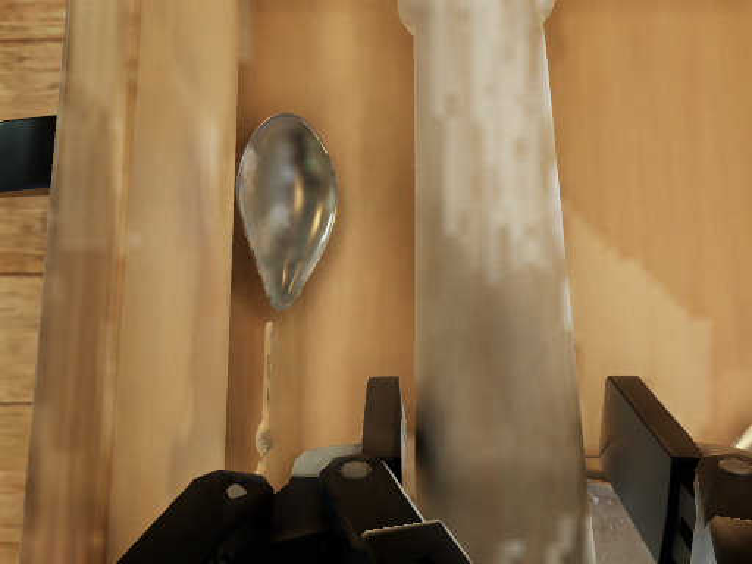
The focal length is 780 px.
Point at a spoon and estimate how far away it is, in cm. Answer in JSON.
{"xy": [298, 175], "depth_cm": 20.7}
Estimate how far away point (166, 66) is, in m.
0.146
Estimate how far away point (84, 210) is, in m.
0.121
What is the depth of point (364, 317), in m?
0.209
